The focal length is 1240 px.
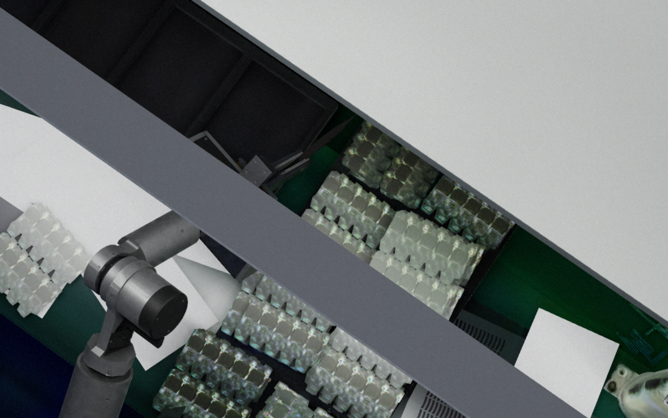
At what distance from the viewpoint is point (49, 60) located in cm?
61.5

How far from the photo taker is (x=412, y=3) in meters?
1.129

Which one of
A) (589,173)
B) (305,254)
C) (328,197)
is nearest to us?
(305,254)

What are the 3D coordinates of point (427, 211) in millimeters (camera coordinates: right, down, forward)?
(115, 4, 1532)

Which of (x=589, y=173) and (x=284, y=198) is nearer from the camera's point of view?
(x=589, y=173)

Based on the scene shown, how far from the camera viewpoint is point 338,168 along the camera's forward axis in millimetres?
1533

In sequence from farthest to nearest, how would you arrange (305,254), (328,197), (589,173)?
(328,197) → (589,173) → (305,254)

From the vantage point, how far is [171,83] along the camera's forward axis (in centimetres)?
156.7

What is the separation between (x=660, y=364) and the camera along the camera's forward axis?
154.1cm

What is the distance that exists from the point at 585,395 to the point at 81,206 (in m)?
0.663

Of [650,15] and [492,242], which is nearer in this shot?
[650,15]

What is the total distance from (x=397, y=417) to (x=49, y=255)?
47.0cm

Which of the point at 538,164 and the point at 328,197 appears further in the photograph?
the point at 328,197

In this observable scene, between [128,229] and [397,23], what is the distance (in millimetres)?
554

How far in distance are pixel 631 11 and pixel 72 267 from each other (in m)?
0.756

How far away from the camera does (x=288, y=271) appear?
60.1cm

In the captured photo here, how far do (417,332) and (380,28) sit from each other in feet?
1.875

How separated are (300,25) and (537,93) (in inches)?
8.74

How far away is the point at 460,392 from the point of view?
593mm

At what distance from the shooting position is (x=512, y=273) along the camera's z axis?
5.102 feet

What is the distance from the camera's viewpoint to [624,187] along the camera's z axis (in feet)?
3.628

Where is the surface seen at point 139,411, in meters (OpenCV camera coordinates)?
(-0.236, 0.245, 1.509)

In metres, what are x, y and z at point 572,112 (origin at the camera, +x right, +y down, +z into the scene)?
(0.214, -0.087, 1.116)
